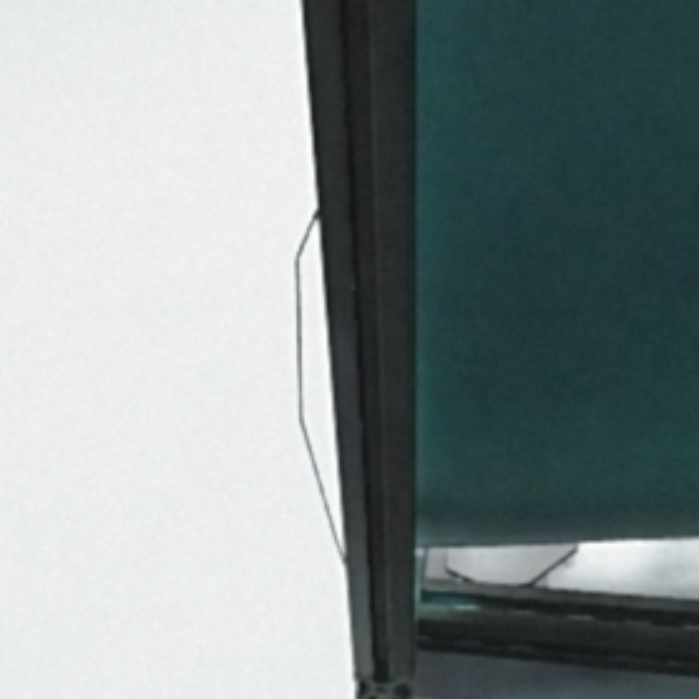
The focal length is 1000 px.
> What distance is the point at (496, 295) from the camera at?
The camera is 27.3 cm from the point at (496, 295).
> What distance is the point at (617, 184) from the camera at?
The camera is 25.0 cm from the point at (617, 184).
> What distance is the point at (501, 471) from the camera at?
The camera is 31.3 cm from the point at (501, 471).
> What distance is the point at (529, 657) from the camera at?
The camera is 35.7 cm from the point at (529, 657).
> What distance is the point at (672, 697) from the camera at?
The camera is 34.6 cm from the point at (672, 697).
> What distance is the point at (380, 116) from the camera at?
The camera is 21.0 cm from the point at (380, 116).
